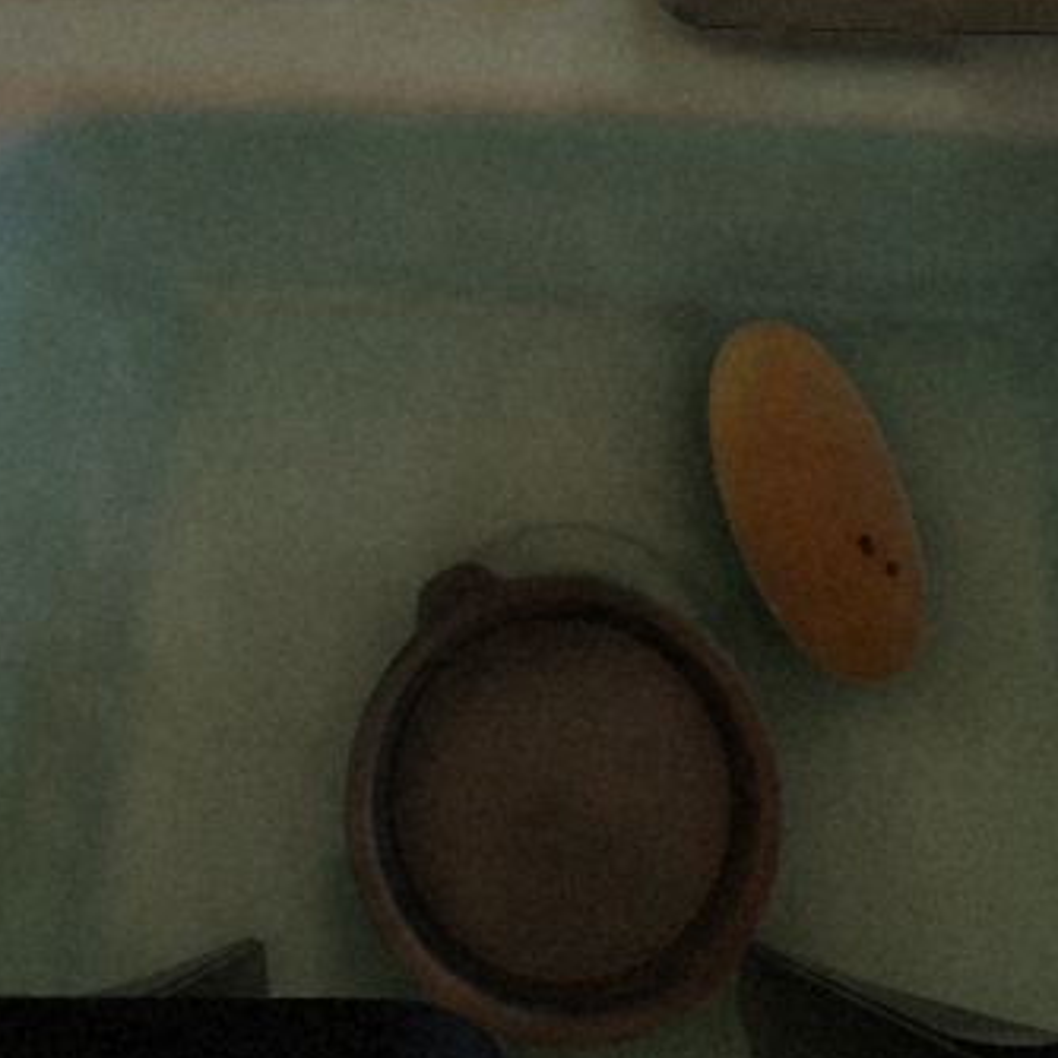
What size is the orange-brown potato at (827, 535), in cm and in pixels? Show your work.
Physical size ≈ 6.5 cm
Opposite edges: (744, 326), (886, 680)
Apparent size = √((886 - 744)² + (680 - 326)²) = 381 px
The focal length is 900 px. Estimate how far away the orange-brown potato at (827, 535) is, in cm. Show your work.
Distance = focal length × physical size / apparent size = 900 × 6.5 / 381 = 15.4 cm
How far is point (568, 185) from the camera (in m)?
0.154
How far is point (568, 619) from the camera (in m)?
0.149
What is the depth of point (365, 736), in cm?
13.7
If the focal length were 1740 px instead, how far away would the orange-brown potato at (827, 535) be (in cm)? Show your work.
Distance = focal length × physical size / apparent size = 1740 × 6.5 / 381 = 29.7 cm
